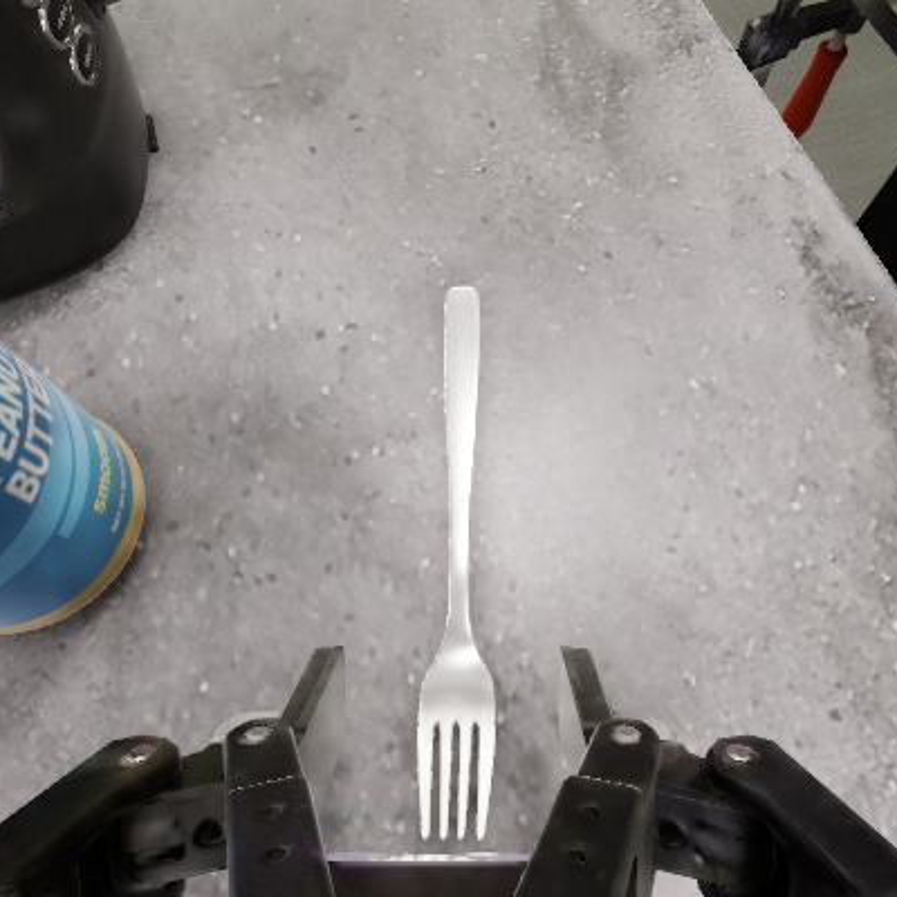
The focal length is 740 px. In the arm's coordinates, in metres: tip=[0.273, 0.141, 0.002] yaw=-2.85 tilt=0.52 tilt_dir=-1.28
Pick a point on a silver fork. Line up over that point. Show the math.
Silver fork: at (447, 687)
Where the gripper would land: (457, 690)
Gap right in the image ≈ -0.004 m
Gap up in the image ≈ 0.001 m
Image right, in the arm's axes = (cos(yaw), sin(yaw)) = (cos(-2.85), sin(-2.85)) = (-0.958, -0.287)
Image up, in the arm's axes = (-sin(yaw), cos(yaw)) = (0.287, -0.958)
Move = gap right · image right + gap up · image up = -0.004 · (-0.958, -0.287) + 0.001 · (0.287, -0.958) = (0.004, 0.000) m
Target = tip + move = (0.273, 0.141) + (0.004, 0.000) = (0.277, 0.141) m
Length of the move = √(0.004² + 0.000²) = 0.004 m
Lined up before moving (within 0.02 m)? 0.004 < 0.02, so yes
